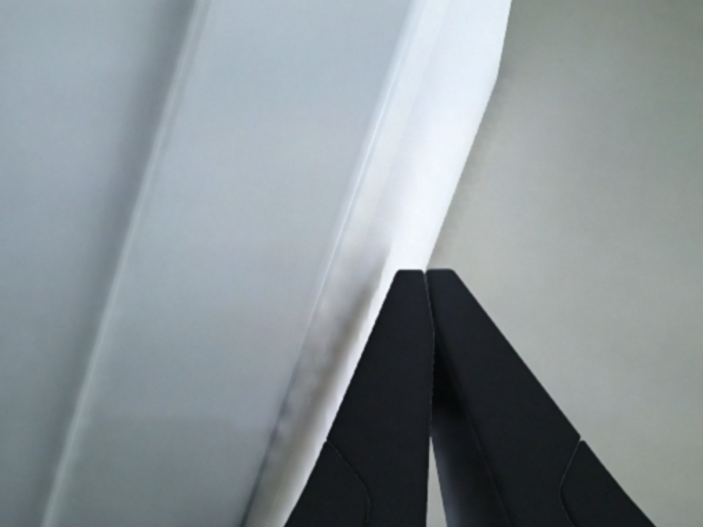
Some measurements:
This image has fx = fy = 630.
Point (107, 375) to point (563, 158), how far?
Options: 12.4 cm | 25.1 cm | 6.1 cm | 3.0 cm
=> 25.1 cm
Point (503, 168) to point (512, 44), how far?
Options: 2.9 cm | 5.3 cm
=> 5.3 cm
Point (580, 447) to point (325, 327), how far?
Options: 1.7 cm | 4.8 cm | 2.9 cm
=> 2.9 cm
